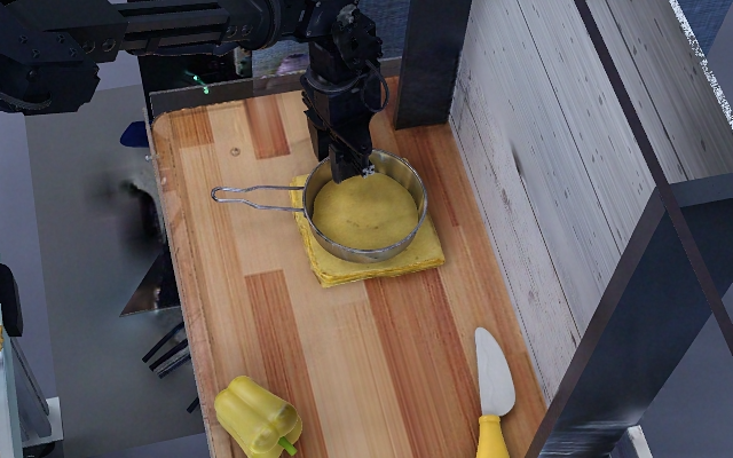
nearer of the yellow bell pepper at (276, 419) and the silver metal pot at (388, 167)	the yellow bell pepper
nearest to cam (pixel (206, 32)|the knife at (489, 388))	pixel (206, 32)
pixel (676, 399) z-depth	57.6 inches
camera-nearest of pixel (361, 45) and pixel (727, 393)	pixel (361, 45)
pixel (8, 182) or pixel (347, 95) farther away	pixel (8, 182)
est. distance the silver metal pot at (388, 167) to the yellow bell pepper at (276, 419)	9.9 inches
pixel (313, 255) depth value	36.5 inches
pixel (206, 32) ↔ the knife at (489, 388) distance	13.6 inches
